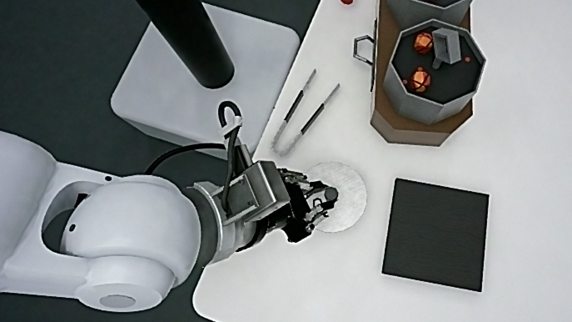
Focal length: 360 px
how far away is the black square slab @ x=435, y=215 from the camera in this shot
No need to be exact. Tell me briefly. Answer: It's roughly 0.56 metres from the lens.
how far away is the grey octagonal container @ x=463, y=74 from the camera in this shot
No need to be exact. Tell me briefly. Answer: It's roughly 0.49 metres from the lens.
how far away is pixel x=275, y=141 from the camera in this shot
No need to be exact. Tell me briefly. Answer: It's roughly 0.64 metres from the lens.
how far away is pixel x=332, y=284 from the camera in this shot
No need to be exact. Tell me briefly. Answer: It's roughly 0.57 metres from the lens.
how far away is pixel x=411, y=125 from the camera in this shot
No need to be exact. Tell me briefly. Answer: It's roughly 0.54 metres from the lens.
